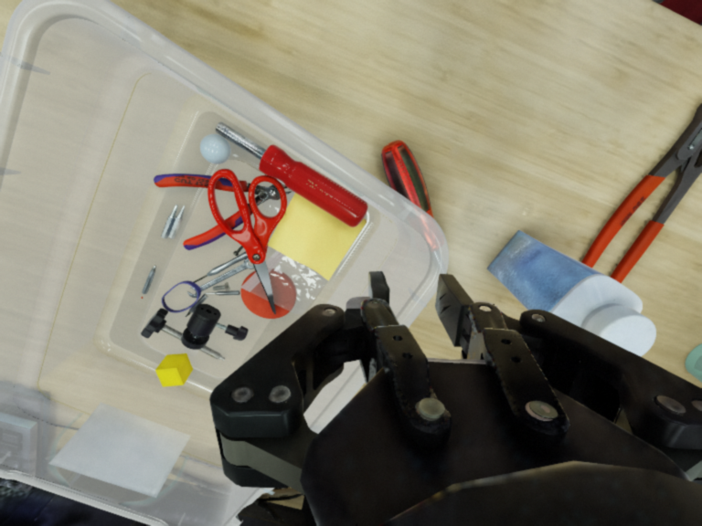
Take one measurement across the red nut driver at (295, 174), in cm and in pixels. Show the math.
True size ≈ 15.7 cm
Endpoints: (216, 125), (363, 217)
Size in pixels = √((363 - 216)² + (217 - 125)²) = 173 px
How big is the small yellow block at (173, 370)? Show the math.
True size ≈ 3.8 cm
Endpoints: (172, 354), (175, 385)
Size in pixels = √((175 - 172)² + (385 - 354)²) = 31 px
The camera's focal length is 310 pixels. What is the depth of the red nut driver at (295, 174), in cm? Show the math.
Depth = focal length · true size / size in pixels = 310 · 15.7 / 173 = 28.1 cm
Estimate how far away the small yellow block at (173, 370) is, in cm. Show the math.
Depth = focal length · true size / size in pixels = 310 · 3.8 / 31 = 38.0 cm
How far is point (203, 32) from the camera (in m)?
0.269
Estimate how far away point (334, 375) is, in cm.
12.2
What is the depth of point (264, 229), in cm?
31.3
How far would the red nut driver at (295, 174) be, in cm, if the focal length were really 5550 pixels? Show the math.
Depth = focal length · true size / size in pixels = 5550 · 15.7 / 173 = 503.7 cm
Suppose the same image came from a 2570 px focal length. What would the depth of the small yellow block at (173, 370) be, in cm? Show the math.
Depth = focal length · true size / size in pixels = 2570 · 3.8 / 31 = 315.0 cm
